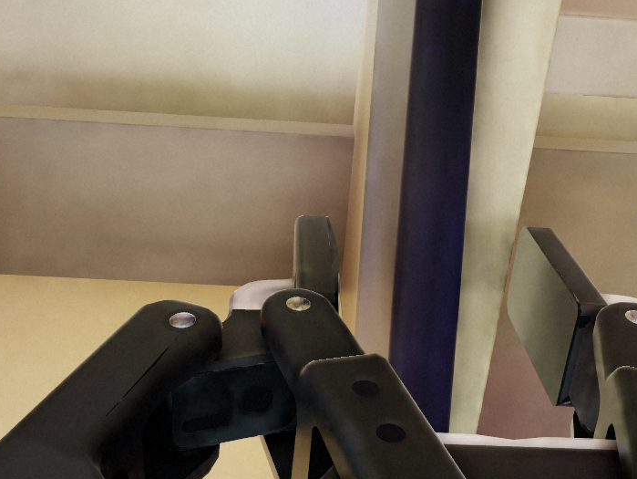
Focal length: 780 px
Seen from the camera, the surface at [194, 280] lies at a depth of 444 mm.
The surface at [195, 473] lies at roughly 122 mm from the camera.
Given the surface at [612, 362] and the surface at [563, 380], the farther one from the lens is the surface at [563, 380].
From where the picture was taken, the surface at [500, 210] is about 175 mm away.
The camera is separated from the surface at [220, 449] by 323 mm.
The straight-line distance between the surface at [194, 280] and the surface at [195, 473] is 326 mm.
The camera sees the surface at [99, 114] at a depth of 414 mm.
